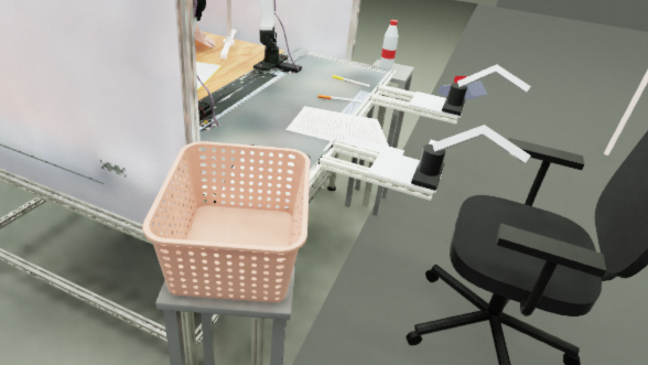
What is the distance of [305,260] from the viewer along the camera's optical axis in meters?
2.078

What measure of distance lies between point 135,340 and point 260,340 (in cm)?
57.0

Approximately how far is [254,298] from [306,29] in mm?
1569

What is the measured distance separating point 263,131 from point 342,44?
0.853 meters

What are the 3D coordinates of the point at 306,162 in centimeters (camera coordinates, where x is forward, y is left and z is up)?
(100.2, 3.9, 4.4)

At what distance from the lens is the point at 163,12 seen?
917mm

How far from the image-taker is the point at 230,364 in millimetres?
1614

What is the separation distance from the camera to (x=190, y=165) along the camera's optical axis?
1.027 meters

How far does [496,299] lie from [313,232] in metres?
0.889

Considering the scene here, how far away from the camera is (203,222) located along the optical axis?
105.5 cm

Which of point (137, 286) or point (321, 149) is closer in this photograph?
point (321, 149)

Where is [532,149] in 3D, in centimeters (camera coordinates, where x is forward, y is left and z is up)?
(169.1, -76.5, 12.3)

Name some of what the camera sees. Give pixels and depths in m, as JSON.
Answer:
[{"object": "pink basket", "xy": [223, 249], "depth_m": 0.783}, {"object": "bottle", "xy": [389, 53], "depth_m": 1.996}]

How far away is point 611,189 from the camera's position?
156.1 centimetres

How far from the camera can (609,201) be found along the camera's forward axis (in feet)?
5.021

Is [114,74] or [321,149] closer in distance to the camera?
[114,74]

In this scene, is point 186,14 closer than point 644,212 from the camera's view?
Yes

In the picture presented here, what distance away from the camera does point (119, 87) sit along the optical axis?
1071mm
